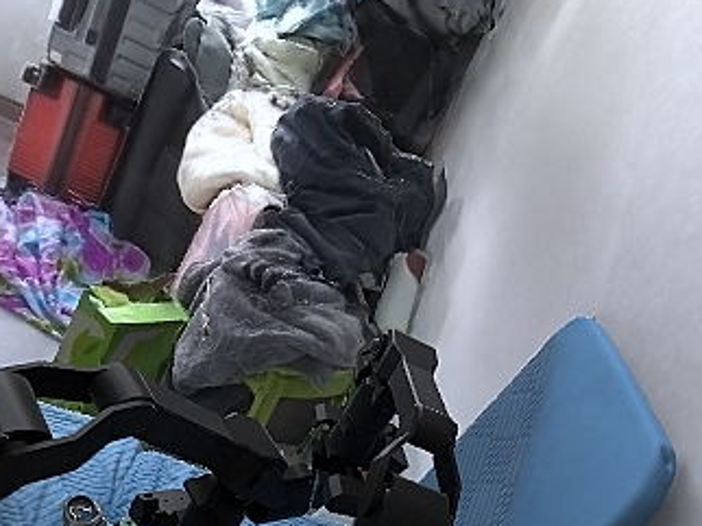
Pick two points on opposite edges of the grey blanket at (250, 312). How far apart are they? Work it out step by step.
Physical size ≈ 39.7 cm
Edge pixels: (183, 312), (368, 312)
Size in pixels = 368 − 183 = 185 px
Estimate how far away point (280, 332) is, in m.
1.271
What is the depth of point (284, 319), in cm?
129.4
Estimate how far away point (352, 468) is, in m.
0.906
